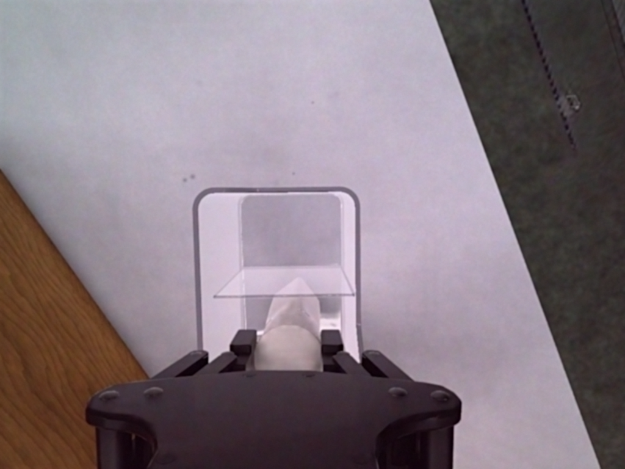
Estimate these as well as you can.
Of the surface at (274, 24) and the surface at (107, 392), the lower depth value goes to the surface at (107, 392).
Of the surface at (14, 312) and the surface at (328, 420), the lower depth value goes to the surface at (328, 420).
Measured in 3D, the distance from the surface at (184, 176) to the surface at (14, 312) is 10.6 cm.
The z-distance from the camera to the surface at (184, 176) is 26.9 cm.
